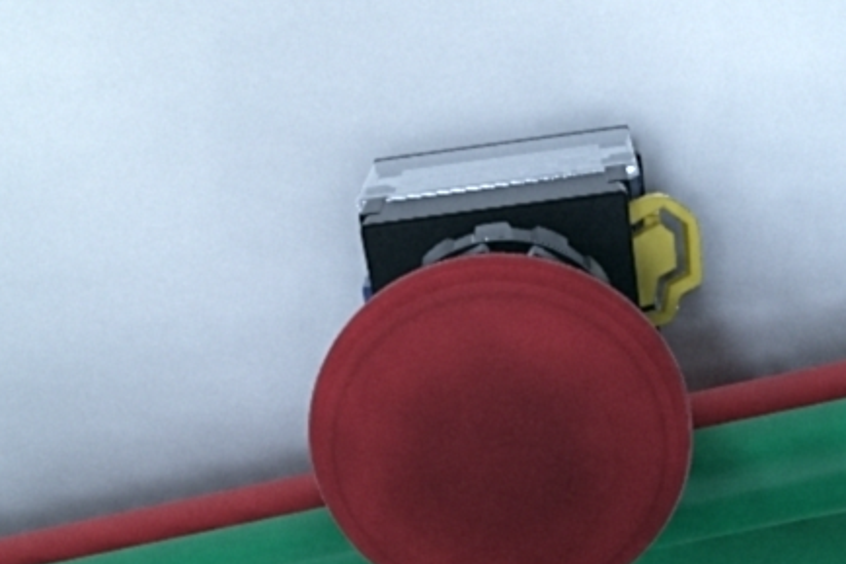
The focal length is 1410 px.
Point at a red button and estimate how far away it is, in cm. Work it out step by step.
Position in the image: (464, 399)
Edge pixels: (325, 355), (681, 375)
Size in pixels = √((681 − 325)² + (375 − 355)²) = 357 px
Real size ≈ 3.4 cm
Distance = focal length × real size / size in pixels = 1410 × 3.4 / 357 = 13.4 cm
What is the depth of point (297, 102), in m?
0.197
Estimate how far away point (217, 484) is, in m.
0.221
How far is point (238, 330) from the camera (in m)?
0.211
